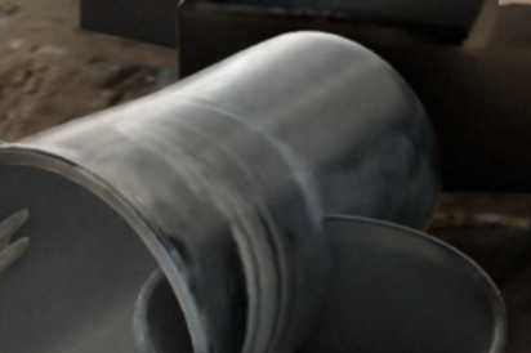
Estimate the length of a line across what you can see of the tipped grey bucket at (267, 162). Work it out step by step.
Actual size: about 11.0 cm
Edge pixels: (71, 121), (295, 350)
Apparent size = sqrt((295 - 71)^2 + (350 - 121)^2) = 320 px
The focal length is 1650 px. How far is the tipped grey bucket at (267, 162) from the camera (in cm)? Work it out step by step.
Depth = focal length * actual size / apparent size = 1650 * 11.0 / 320 = 56.7 cm
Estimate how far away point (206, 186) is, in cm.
53.5
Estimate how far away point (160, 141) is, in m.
0.545
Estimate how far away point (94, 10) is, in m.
0.874
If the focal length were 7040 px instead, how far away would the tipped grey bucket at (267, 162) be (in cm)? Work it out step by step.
Depth = focal length * actual size / apparent size = 7040 * 11.0 / 320 = 242.0 cm
